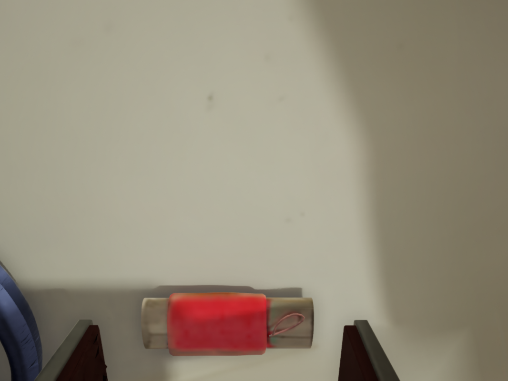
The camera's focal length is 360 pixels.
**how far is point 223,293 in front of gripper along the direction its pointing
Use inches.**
Estimated 0.5 in.

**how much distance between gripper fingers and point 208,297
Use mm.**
Around 16 mm, I'd say.

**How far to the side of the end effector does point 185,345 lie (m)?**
0.012 m to the left to line up with point 185,345.

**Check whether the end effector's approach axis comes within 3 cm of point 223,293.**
yes

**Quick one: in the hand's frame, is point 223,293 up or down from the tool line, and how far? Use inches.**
The up/down move of the end effector in its own frame that lines it up with point 223,293 is 0.4 in up.

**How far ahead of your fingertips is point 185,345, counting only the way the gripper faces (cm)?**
Around 0.7 cm forward.

